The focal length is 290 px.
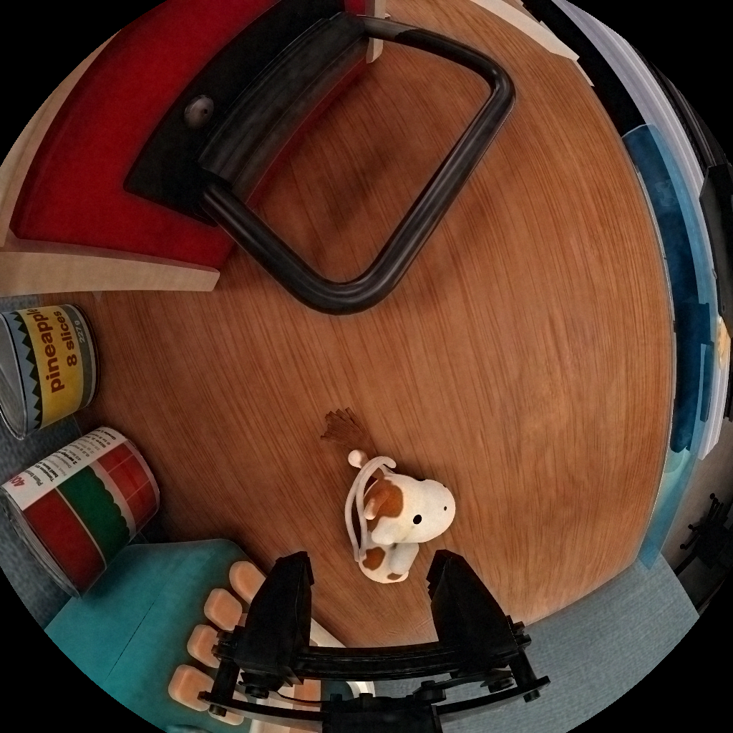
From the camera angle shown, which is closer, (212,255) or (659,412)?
(212,255)

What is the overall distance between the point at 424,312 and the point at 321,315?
3.8 cm

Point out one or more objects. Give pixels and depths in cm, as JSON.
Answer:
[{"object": "white brown toy", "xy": [426, 513], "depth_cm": 9.2}, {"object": "tin can", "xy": [49, 386], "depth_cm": 7.2}]

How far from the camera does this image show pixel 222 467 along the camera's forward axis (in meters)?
0.119

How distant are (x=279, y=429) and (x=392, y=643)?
21.3 cm

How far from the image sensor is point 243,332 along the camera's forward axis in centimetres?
10.5

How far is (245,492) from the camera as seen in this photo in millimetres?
122

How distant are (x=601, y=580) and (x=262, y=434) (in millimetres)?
321

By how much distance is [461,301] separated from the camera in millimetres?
102

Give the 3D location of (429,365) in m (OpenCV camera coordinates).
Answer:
(0.024, 0.000, 0.108)

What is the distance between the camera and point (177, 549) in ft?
0.344

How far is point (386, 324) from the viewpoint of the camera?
10.5 cm

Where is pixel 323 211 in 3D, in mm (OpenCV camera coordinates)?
(-16, -58, 95)

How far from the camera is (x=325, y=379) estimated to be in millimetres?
109

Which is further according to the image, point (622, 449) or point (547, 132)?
point (622, 449)

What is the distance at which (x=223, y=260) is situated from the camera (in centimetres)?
9.7

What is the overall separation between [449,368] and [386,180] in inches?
3.00
